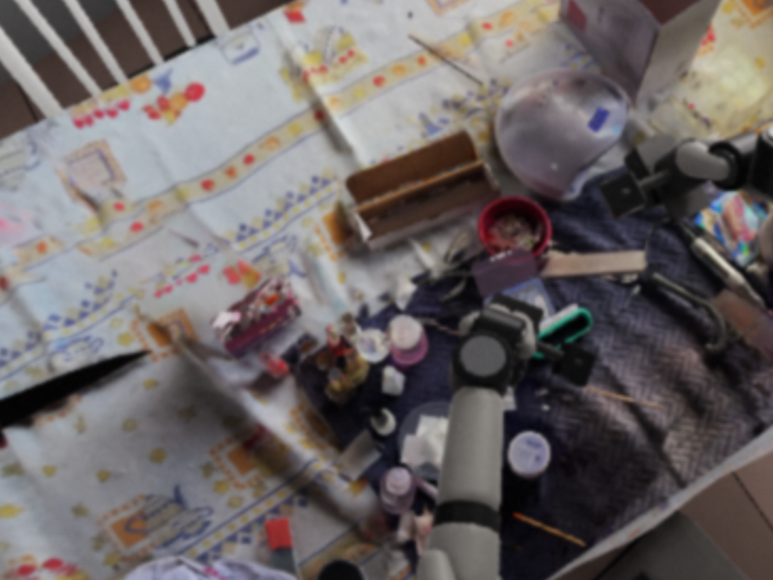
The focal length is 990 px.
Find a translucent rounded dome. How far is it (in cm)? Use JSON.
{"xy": [551, 139], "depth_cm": 134.9}
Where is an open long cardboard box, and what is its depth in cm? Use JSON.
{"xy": [481, 185], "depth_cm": 141.8}
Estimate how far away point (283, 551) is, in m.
1.222
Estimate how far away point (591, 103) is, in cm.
135.6
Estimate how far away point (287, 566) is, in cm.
121.6
